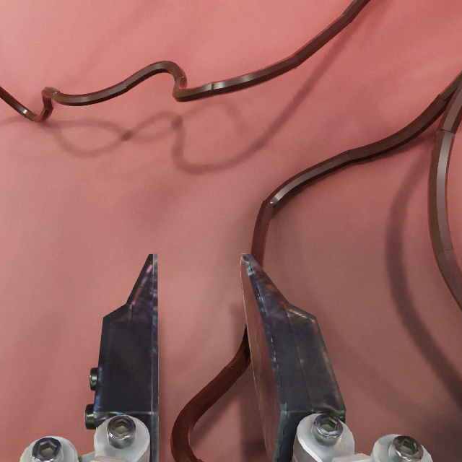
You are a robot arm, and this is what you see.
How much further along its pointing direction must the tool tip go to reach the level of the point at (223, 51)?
11.7 cm
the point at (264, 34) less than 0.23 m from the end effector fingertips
Yes
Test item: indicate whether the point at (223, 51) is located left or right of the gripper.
Right
